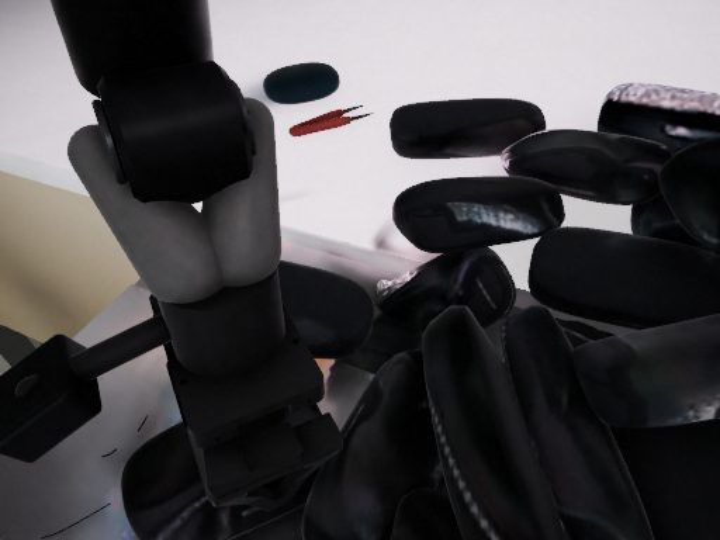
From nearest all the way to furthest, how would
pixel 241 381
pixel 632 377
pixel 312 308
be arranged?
pixel 632 377 → pixel 241 381 → pixel 312 308

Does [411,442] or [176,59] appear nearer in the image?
[176,59]

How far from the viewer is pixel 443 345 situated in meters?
0.276

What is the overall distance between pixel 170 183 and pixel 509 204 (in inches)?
10.94

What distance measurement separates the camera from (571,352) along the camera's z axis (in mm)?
275

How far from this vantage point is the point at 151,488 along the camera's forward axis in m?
0.299

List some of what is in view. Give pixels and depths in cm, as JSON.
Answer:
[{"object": "black elongated oval case", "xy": [632, 161], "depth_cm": 40.9}, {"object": "black pouch", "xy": [453, 343], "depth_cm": 27.0}]

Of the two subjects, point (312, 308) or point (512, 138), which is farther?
point (512, 138)

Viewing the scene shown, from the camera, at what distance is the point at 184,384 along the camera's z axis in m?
0.254

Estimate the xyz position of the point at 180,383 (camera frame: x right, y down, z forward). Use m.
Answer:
(-0.086, 0.054, 0.252)

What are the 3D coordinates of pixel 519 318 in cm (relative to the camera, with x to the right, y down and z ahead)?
(9.2, 2.8, 30.3)

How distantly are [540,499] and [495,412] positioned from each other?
0.040 m

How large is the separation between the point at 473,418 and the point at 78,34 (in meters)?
0.233

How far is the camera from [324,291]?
1.326 ft

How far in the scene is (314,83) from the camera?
0.650 metres

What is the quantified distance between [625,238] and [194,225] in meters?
0.318

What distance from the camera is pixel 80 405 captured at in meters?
0.228

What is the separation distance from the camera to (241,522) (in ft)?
0.990
